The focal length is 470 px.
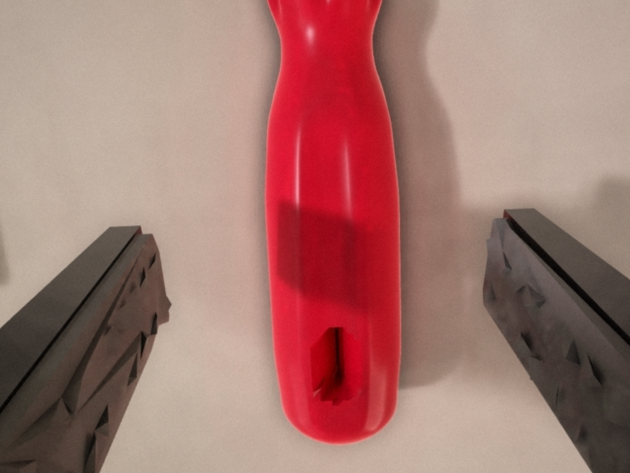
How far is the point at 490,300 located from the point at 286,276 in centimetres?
4.1

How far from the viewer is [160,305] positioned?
0.069 m

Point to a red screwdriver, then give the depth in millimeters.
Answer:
(337,261), 93 millimeters

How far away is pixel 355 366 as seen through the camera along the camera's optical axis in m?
0.100

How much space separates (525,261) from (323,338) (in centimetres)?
5.3

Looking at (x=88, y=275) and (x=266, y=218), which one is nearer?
(x=88, y=275)

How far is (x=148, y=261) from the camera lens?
2.55 inches

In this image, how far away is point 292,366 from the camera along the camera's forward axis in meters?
0.100

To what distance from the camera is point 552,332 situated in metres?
0.051

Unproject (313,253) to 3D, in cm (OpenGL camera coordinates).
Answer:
(0.0, -0.3, -9.3)

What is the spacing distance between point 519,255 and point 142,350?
0.049 m

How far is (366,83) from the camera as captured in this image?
0.090 m

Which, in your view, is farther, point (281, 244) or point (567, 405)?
point (281, 244)

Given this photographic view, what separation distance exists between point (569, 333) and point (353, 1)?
0.222 ft

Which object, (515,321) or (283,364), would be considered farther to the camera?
(283,364)

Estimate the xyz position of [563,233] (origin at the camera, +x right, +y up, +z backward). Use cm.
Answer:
(3.2, 0.0, -6.1)

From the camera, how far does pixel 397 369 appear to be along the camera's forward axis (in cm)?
10.4

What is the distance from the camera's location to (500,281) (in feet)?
0.214
